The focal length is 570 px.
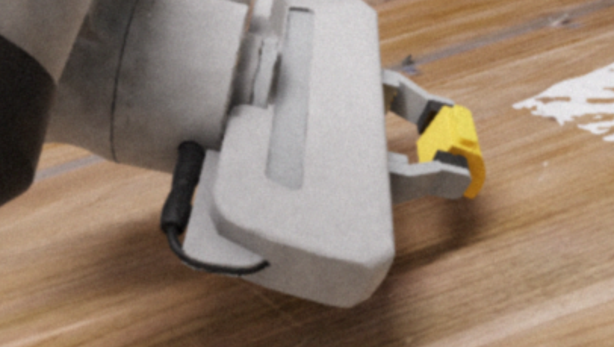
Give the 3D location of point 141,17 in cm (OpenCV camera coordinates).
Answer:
(-6.9, -6.5, 23.8)

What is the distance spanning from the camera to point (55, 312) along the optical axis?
1.082 ft

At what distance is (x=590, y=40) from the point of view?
1.710 feet

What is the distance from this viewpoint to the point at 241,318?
0.29 meters

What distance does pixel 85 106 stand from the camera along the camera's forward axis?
0.24m

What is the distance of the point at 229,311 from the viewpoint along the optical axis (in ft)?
0.97

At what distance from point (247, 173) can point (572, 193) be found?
202 mm

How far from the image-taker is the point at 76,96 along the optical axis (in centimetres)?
23.8

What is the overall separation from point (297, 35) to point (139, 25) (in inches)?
3.81

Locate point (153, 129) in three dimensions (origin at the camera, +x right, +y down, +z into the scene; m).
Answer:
(-0.066, -0.019, 0.243)

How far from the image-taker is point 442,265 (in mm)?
292

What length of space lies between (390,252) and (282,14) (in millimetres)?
157

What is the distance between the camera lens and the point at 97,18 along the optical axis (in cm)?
22.9

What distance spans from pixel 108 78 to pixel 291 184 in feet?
0.28

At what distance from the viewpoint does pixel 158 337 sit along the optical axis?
0.956ft

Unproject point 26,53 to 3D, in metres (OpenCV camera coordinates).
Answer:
(-0.072, -0.031, 0.147)

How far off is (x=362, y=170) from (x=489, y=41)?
0.40m
